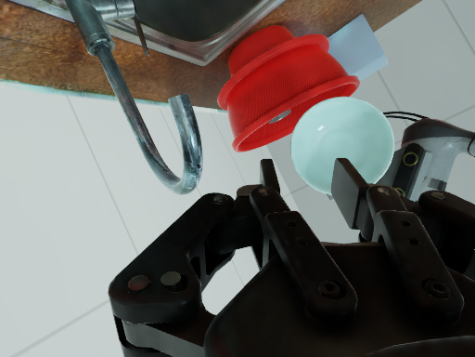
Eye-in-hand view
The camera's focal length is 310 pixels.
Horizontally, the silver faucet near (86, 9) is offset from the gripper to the left.
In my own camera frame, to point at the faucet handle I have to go up.
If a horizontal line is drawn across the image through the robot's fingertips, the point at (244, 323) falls below it.
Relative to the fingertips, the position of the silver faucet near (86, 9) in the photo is higher.
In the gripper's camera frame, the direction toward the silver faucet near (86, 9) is up.
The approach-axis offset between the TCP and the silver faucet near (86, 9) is 343 mm.
